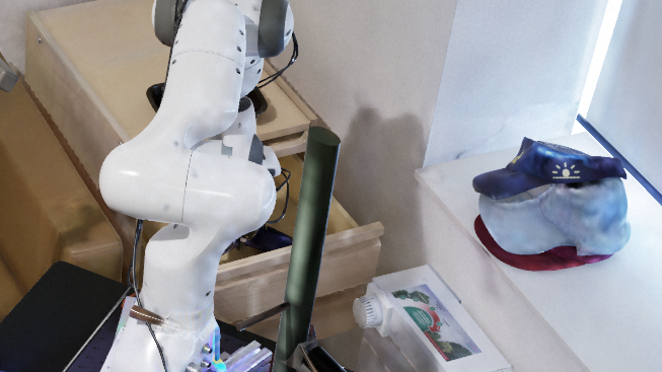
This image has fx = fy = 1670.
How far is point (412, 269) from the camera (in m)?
3.206
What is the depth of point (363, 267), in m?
3.235
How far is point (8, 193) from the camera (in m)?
3.269
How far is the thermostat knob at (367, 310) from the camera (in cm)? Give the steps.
Physical size ≈ 6.2 cm
Edges: (362, 296), (373, 327)
Size in the image = sqrt((373 - 362)^2 + (327 - 296)^2) = 33 px
Distance from the camera = focal length * physical size / size in the image = 1670 * 6.2 / 33 = 313.8 cm
